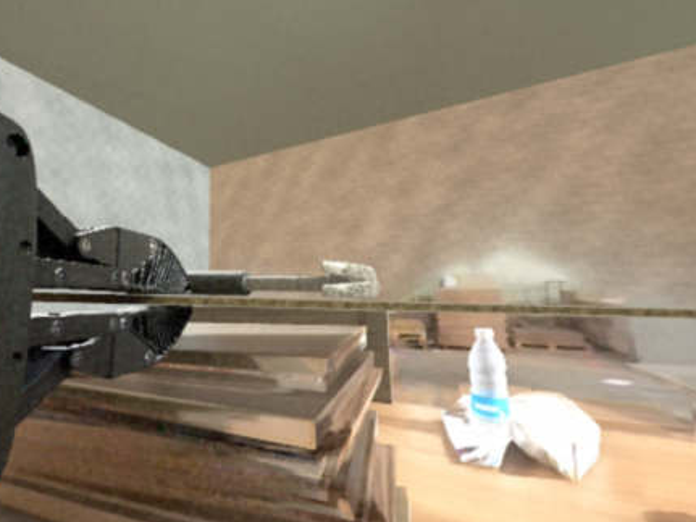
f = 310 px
Operator: From the camera, how far is the flat panel at pixel (435, 306)?
Robot: ~163 mm.
Operator: Depth reading at the surface at (189, 422)?
Robot: ~195 mm.
Operator: How far away does the crumpled white wrapper at pixel (473, 443) sit from the point where this was shot?
Robot: ~614 mm.
Operator: In this picture, how far from the camera is the clear water bottle at pixel (494, 408)?
Robot: ~678 mm.
Operator: the depth at the surface at (134, 256)?
Robot: ~116 mm.
Operator: Could you estimate how far the crumpled rag at pixel (556, 429) is from the camera?
Robot: ~630 mm.
